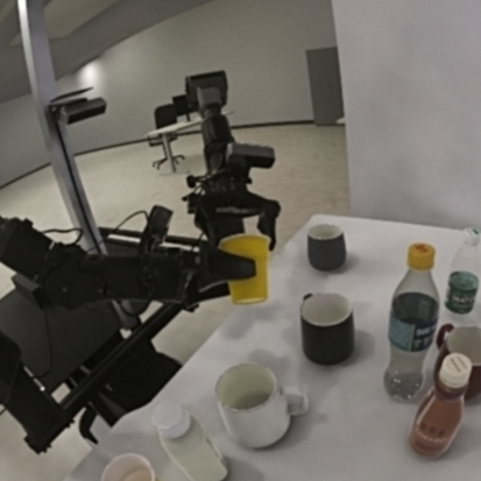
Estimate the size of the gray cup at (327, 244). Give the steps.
True size ≈ 11.7 cm
Endpoints: (327, 223), (327, 271)
Apparent size = 271 - 223 = 48 px
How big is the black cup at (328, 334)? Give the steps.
True size ≈ 12.1 cm
Endpoints: (328, 292), (328, 365)
Apparent size = 365 - 292 = 73 px
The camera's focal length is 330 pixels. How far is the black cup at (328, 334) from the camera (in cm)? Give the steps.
Depth = focal length * true size / apparent size = 330 * 12.1 / 73 = 54.7 cm
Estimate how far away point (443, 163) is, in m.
0.805
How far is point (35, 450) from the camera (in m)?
0.407
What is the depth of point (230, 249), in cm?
42.3
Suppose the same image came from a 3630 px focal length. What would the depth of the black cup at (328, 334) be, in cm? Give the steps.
Depth = focal length * true size / apparent size = 3630 * 12.1 / 73 = 601.7 cm
